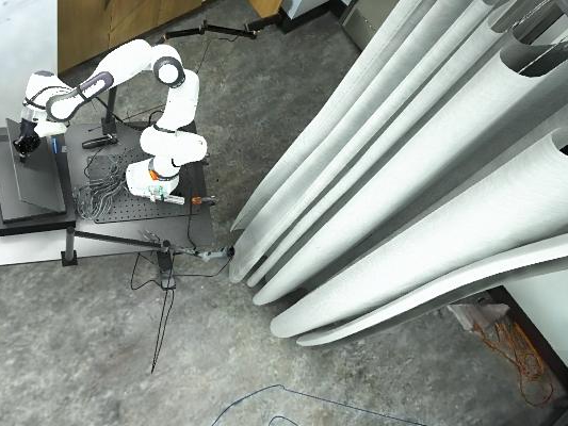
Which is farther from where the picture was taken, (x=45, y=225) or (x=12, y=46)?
(x=12, y=46)

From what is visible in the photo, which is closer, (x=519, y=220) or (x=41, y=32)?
(x=519, y=220)

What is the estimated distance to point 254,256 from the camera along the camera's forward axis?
335.5cm

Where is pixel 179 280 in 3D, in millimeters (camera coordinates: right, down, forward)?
(-564, 365, 3711)

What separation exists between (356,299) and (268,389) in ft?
3.645

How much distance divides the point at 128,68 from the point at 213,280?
1.617 meters

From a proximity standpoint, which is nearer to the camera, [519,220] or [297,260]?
[519,220]

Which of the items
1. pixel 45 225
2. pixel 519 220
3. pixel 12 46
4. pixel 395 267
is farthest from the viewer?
pixel 12 46

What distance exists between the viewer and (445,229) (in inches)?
79.55

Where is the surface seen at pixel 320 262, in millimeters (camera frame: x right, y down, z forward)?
(161, 221, 3073)

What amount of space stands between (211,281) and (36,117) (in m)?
1.570

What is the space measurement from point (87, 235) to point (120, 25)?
1677 mm

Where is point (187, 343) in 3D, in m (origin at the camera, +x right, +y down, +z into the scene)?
(-0.509, 0.685, 3.611)

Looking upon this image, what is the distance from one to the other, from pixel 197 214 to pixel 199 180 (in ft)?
0.539

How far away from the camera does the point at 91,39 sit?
3.670 m

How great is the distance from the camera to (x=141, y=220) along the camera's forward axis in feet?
9.610

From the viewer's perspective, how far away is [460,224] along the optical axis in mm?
1957

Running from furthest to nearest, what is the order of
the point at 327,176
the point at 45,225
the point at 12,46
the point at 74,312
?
1. the point at 74,312
2. the point at 12,46
3. the point at 45,225
4. the point at 327,176

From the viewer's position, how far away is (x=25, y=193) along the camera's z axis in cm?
251.7

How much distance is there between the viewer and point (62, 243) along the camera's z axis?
2.797 metres

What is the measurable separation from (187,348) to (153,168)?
3.895ft

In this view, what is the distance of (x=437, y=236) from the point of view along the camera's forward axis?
6.807 ft

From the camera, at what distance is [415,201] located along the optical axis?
259.6cm
